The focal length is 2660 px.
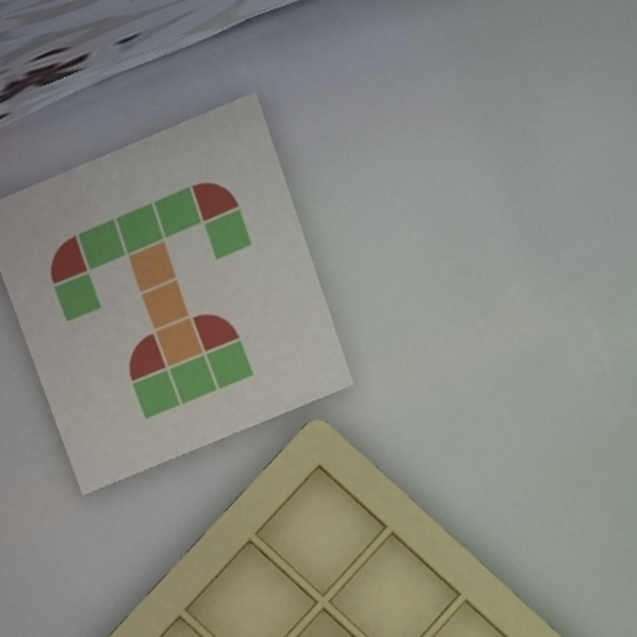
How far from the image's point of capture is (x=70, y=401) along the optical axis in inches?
30.26

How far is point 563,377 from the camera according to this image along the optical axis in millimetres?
781

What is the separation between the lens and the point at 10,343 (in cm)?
77.3

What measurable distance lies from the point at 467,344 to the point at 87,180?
121mm

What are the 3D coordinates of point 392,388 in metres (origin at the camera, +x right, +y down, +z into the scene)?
(0.022, 0.020, 0.778)

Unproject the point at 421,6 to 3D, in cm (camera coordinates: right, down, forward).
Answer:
(3.1, -9.3, 79.8)

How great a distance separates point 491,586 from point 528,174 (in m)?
0.124

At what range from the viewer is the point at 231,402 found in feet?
2.530

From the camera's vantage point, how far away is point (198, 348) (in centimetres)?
77.3

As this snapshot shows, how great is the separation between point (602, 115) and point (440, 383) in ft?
0.313

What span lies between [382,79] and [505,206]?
53 millimetres

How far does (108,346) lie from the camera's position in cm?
77.2

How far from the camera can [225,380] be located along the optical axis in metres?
0.772

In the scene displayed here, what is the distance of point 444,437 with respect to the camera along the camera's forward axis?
30.55 inches
